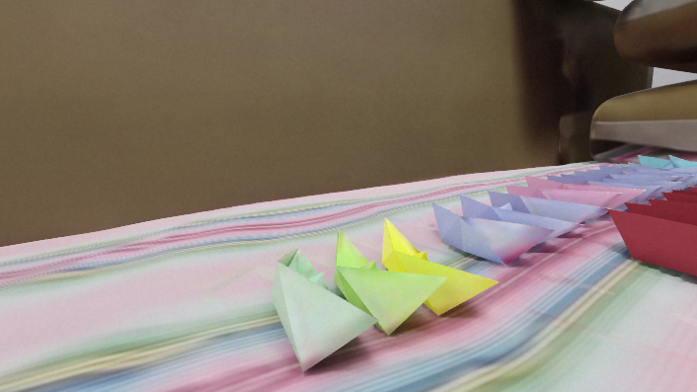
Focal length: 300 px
[request] What's the camera's distance to the lime paper boat located at [404, 298]? (Unit: centimetres) Just the number.
[reply] 11.3
[request] What's the camera's distance to the lavender paper boat located at [503, 250]? (Unit: centimetres) Just the number.
[reply] 16.6
[request] What's the camera's distance to the surface at [580, 315]? (Unit: centimetres) Just the number.
[reply] 12.3
[request] What's the camera's distance to the surface at [147, 276]? (Unit: centimetres) Just the number.
[reply] 16.8
[request] What's the camera's distance to the surface at [74, 243]? (Unit: centimetres) Just the number.
[reply] 24.3
[request] What's the camera's distance to the surface at [215, 230]? (Unit: centimetres) Just the number.
[reply] 24.7
[request] which one closer to camera, the surface at [95, 334] or the surface at [242, 250]?
[reply] surface at [95, 334]
[request] how far away is the lavender paper boat located at [503, 250] from the lime paper boat located at [404, 298]
(Unit: centimetres) Just the number.
[reply] 8.5
